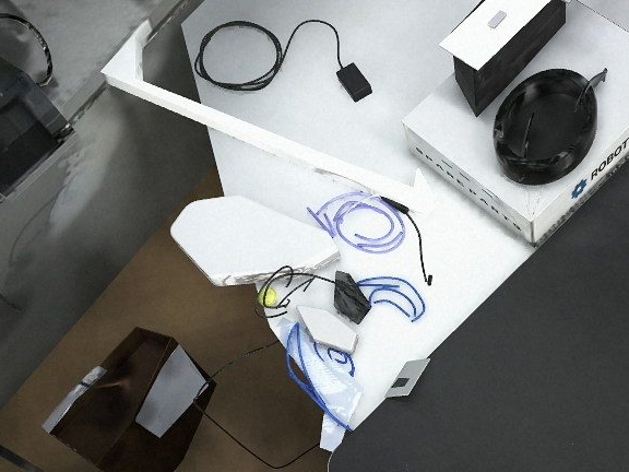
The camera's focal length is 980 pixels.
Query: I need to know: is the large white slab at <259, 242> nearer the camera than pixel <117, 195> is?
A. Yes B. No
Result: A
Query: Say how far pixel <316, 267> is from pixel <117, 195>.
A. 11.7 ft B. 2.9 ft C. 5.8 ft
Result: B
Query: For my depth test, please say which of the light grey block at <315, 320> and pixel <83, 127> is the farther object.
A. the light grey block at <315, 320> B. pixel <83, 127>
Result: B
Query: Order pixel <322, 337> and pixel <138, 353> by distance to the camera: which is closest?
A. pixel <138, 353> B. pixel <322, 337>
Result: B
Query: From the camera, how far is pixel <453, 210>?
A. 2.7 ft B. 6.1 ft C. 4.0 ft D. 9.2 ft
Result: B
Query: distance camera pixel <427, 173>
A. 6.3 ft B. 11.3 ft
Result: A
